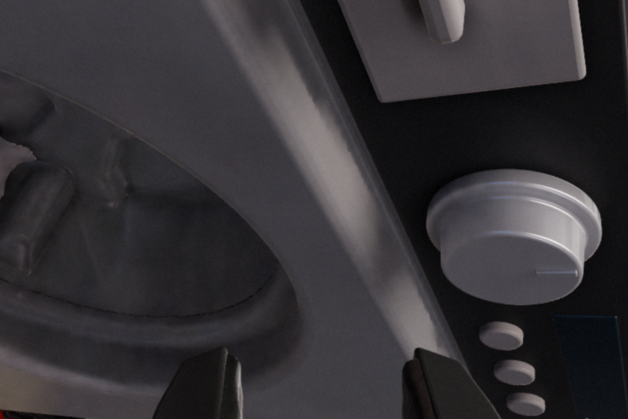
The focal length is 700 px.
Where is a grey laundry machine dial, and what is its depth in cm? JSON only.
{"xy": [539, 255], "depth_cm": 19.2}
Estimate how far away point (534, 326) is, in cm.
26.0
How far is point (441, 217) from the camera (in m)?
0.210
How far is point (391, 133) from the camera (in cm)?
19.7
